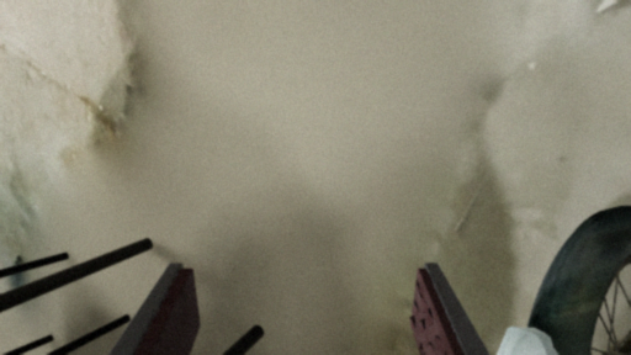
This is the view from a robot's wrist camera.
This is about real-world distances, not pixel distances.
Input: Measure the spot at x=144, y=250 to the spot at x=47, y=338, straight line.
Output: 754 mm.
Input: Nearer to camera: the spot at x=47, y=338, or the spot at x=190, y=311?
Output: The spot at x=190, y=311.
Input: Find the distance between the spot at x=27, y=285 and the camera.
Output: 974 mm.
